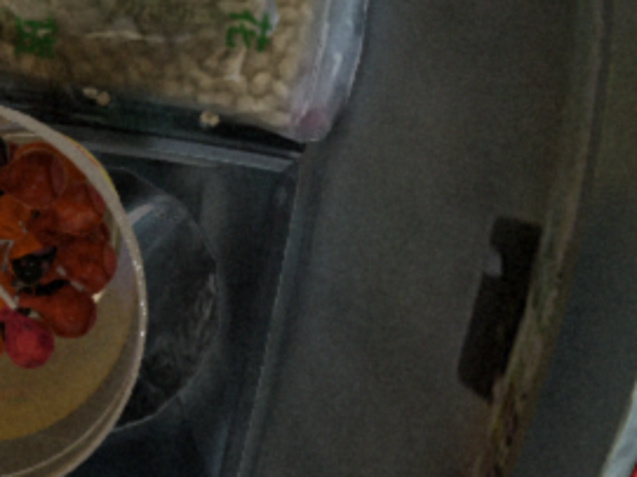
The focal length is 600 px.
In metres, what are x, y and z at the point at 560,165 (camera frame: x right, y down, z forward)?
(0.084, -0.027, 0.198)

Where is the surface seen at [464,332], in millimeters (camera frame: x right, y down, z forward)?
(59, 35, 236)

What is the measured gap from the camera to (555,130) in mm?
202

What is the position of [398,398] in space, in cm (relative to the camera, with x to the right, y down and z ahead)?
(3.9, 7.2, 27.2)

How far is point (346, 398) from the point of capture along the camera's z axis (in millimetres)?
322

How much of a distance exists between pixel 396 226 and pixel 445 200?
0.146 feet

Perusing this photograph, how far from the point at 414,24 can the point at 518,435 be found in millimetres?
213

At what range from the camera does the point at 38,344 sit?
0.255 m

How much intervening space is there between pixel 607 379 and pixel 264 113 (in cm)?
28.5

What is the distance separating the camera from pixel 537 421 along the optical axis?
0.169 m

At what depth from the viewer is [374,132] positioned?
0.343 metres

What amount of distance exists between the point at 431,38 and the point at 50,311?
230 mm

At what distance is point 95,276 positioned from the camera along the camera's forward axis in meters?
0.261

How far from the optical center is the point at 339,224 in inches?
14.68

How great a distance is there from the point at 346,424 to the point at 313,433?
4.6cm

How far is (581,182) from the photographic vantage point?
0.188 meters

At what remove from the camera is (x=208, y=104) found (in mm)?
376
